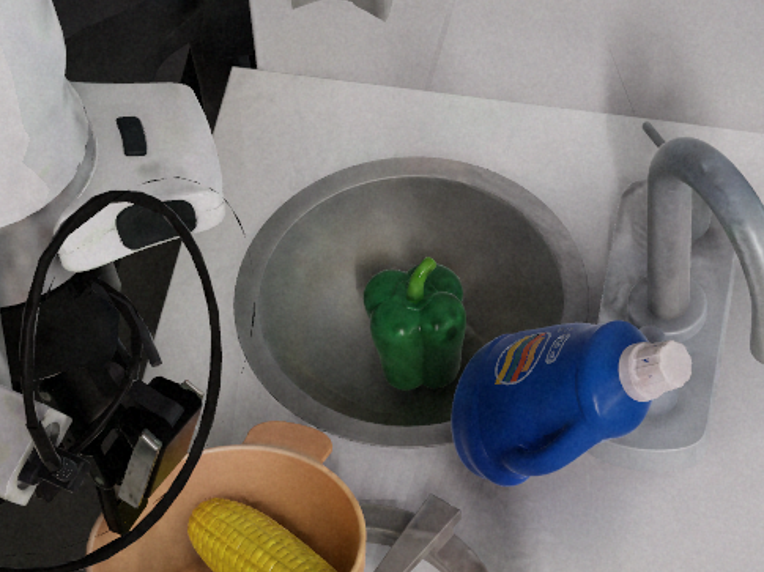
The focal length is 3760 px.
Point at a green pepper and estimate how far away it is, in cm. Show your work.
Pixel: (424, 341)
Endpoints: (407, 271), (434, 387)
Span in pixels = sqrt((434 - 407)**2 + (387 - 271)**2) = 119 px
Real span ~ 5.8 cm
Depth = focal length * real span / span in pixels = 3760 * 5.8 / 119 = 183.3 cm
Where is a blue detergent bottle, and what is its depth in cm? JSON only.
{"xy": [561, 397], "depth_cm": 161.7}
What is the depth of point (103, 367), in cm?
150.0
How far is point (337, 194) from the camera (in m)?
1.783
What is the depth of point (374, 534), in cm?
166.6
